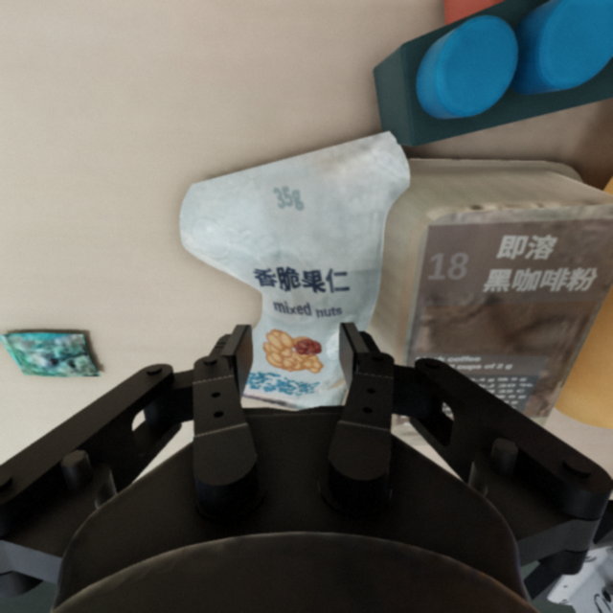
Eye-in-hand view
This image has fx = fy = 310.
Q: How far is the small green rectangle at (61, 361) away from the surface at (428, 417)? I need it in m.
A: 0.231m
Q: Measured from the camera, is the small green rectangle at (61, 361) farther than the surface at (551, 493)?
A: yes
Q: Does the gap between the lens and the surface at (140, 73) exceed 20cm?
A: no
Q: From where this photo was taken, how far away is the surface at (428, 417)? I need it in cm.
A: 11.0cm
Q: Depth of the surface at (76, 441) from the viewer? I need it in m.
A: 0.076m
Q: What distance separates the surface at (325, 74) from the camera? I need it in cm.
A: 14.2cm
